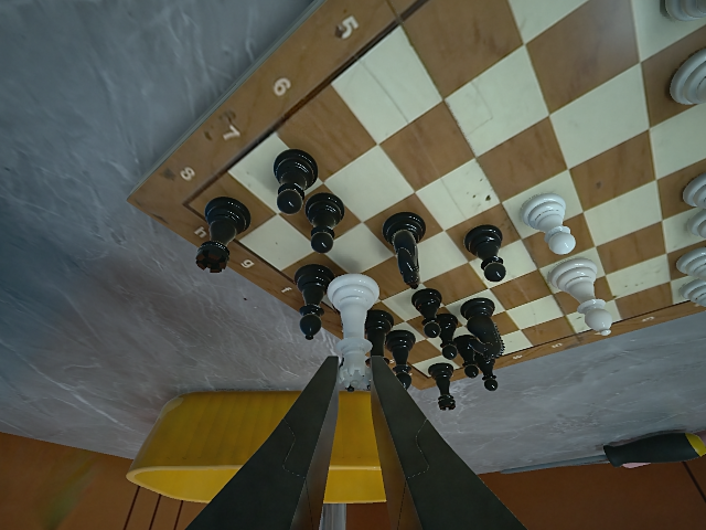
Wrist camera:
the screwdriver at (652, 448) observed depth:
0.397 meters
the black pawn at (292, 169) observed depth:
0.119 meters
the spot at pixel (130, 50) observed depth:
0.112 meters
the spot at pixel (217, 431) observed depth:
0.277 meters
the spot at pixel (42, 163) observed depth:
0.142 meters
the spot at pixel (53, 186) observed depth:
0.150 meters
